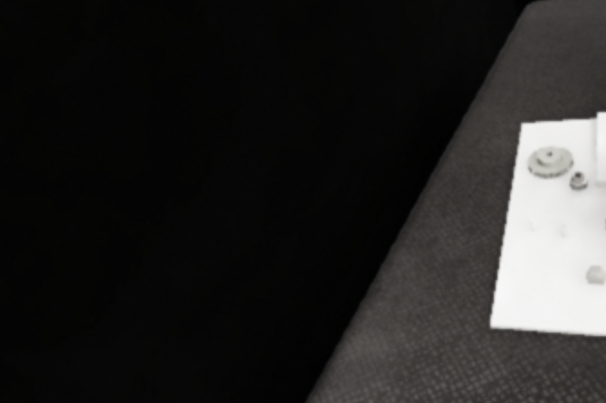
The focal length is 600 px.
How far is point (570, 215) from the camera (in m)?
0.798
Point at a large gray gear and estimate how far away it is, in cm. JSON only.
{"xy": [563, 161], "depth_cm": 86.0}
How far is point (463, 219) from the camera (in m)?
0.864
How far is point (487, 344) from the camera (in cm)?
70.8
